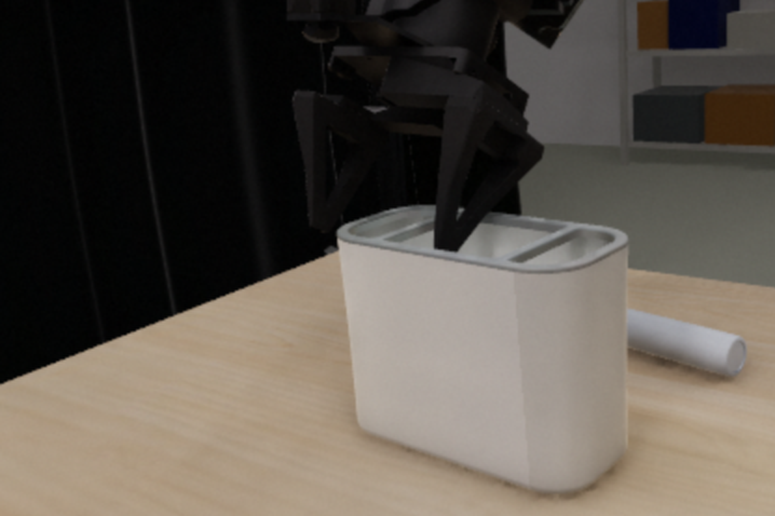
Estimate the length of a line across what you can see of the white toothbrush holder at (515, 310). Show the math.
Real size ≈ 14.4 cm
Edge pixels: (350, 350), (625, 350)
Size in pixels = 625 - 350 = 275 px
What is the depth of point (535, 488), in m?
0.433
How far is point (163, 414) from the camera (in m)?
0.544
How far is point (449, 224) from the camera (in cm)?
47.4
